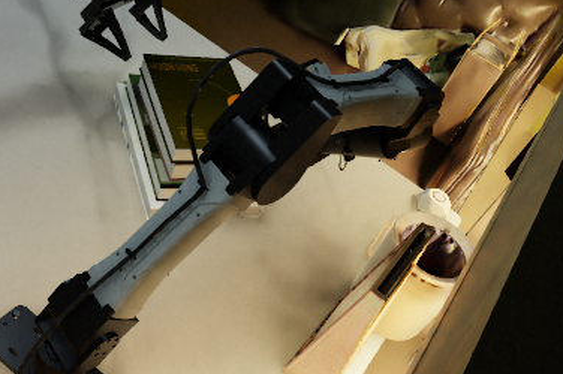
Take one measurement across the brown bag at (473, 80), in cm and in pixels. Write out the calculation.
True size: about 10.7 cm
Endpoints: (455, 67), (488, 91)
Size in the image = sqrt((488 - 455)^2 + (91 - 67)^2) = 41 px
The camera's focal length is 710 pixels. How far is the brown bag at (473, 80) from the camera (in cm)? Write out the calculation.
Depth = focal length * true size / size in the image = 710 * 10.7 / 41 = 185.3 cm
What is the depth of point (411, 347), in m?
1.24
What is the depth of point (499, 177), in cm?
166.5
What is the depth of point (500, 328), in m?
0.56
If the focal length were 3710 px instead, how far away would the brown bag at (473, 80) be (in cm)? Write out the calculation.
Depth = focal length * true size / size in the image = 3710 * 10.7 / 41 = 968.2 cm
